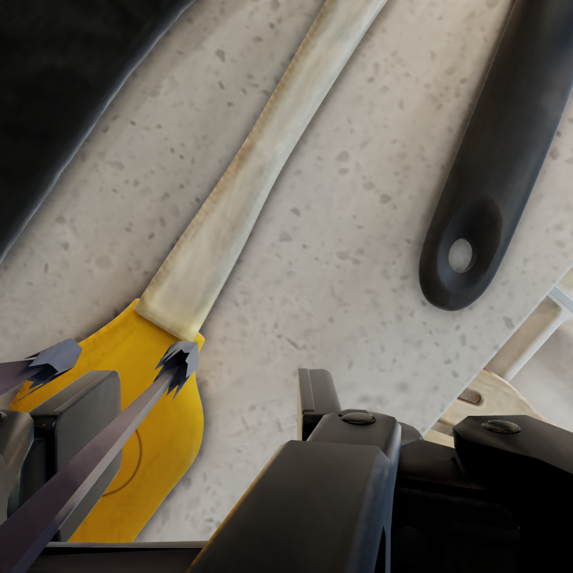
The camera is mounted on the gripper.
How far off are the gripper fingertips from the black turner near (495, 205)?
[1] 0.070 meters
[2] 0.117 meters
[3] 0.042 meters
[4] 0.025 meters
2
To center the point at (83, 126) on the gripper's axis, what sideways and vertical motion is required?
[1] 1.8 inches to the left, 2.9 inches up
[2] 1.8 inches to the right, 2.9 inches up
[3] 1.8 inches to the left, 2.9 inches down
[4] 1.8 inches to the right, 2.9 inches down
1
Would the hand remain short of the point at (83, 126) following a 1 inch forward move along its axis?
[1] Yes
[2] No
1
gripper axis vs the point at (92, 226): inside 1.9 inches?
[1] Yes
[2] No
2
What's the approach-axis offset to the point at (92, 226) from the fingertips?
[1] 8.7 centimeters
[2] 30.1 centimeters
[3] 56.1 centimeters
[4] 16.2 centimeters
1
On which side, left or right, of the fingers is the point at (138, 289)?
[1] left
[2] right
1
